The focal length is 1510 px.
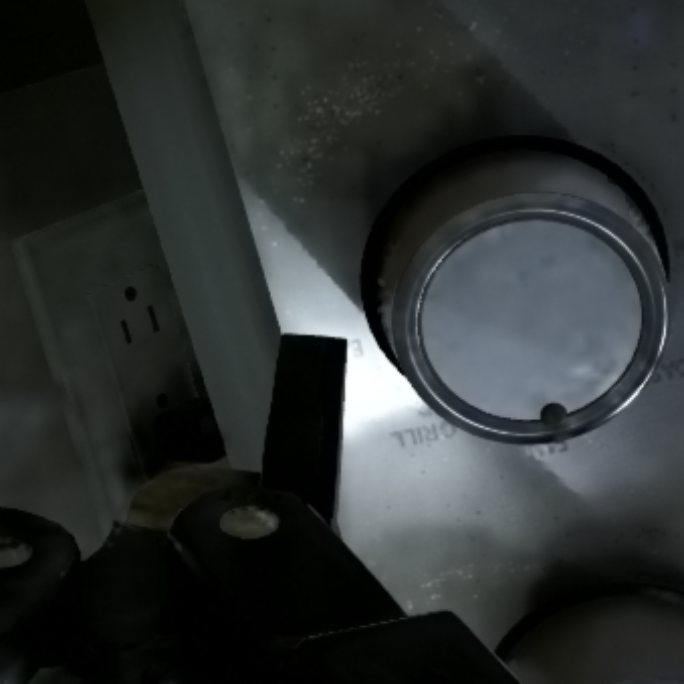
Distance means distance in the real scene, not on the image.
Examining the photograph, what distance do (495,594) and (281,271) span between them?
0.06 m

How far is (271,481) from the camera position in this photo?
0.420ft

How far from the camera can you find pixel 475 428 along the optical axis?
0.593 feet

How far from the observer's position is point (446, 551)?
21.2 cm

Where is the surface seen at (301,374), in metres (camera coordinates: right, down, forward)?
(-0.004, 0.003, 0.147)

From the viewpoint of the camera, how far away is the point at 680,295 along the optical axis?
0.20 m

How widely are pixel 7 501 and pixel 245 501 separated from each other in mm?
344

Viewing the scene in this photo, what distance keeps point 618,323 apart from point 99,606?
8.2 centimetres

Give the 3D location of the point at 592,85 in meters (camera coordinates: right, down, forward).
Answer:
(0.031, -0.032, 0.190)

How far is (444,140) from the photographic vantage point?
0.19 m

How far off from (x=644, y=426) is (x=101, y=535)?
30.2 cm

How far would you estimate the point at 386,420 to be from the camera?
20.6cm

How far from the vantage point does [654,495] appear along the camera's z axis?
0.21 m

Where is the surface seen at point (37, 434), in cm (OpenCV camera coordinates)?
(-9.4, 2.9, 46.0)

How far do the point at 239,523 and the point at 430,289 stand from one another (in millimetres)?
66

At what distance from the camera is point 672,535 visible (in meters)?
0.21

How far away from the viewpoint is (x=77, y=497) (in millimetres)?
471

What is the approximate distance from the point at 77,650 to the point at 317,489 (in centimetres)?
2.6
